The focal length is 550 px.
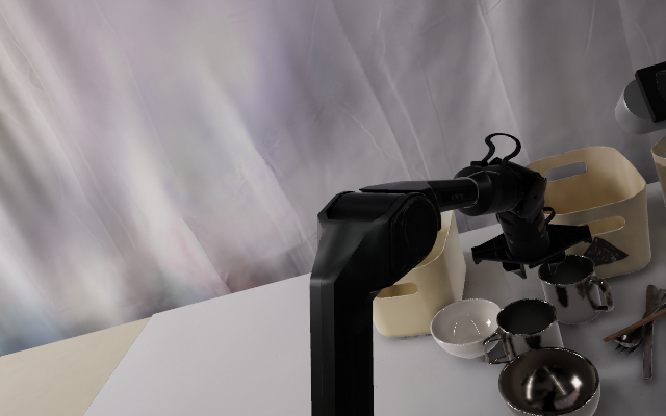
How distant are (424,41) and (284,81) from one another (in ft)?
1.01

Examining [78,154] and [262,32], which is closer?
[262,32]

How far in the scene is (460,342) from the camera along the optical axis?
0.89 m

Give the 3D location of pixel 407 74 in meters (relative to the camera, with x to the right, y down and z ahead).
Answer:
(0.158, -0.285, 1.170)

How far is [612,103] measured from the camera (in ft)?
3.75

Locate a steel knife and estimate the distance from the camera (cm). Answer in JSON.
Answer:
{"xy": [646, 369], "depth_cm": 71.8}

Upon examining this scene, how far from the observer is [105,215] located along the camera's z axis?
139.7 cm

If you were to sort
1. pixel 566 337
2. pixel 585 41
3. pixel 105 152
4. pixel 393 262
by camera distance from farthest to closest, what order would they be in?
pixel 105 152 > pixel 585 41 > pixel 566 337 > pixel 393 262

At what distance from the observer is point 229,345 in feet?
3.79

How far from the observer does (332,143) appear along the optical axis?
124.5 centimetres

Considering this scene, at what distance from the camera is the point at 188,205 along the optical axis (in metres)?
1.34

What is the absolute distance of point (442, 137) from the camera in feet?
4.01

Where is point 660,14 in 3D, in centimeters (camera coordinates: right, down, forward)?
(63.8, -37.8, 107.1)

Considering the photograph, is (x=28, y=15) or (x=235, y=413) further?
(x=28, y=15)

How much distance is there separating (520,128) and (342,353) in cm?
86.5

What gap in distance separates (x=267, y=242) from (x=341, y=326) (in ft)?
3.05

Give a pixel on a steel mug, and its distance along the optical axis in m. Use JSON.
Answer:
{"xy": [537, 317], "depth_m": 0.829}

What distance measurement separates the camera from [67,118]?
4.239 feet

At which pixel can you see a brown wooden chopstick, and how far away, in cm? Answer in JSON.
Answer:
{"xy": [647, 318], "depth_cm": 78.0}

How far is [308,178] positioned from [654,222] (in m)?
0.71
